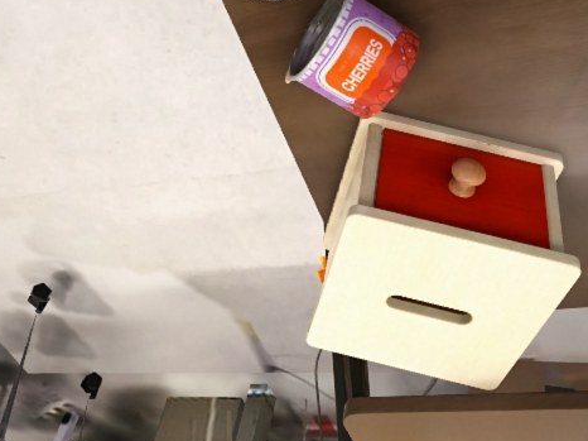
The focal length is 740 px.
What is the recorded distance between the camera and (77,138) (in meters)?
1.613

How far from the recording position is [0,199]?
180.9 centimetres

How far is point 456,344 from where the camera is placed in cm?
54.3

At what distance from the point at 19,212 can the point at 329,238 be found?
1401 millimetres

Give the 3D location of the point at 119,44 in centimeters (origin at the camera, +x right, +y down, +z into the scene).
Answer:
(-33.7, -33.9, 141.3)

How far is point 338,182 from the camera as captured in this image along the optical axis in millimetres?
600

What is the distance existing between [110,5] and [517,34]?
3.391 ft

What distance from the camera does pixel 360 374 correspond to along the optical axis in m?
0.699

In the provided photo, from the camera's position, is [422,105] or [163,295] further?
[163,295]

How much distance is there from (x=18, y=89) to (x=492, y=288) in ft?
4.281

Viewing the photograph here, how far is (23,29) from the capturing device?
142.5 centimetres

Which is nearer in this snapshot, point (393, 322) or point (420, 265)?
point (420, 265)

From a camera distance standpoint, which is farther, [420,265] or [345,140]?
[345,140]

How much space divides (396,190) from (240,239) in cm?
127.7

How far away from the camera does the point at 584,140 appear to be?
53.3 cm

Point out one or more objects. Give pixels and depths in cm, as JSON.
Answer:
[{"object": "wooden box", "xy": [481, 212], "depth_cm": 49.7}]

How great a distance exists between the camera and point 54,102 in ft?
5.083

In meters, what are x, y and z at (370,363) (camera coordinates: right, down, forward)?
(0.203, 0.382, 2.026)
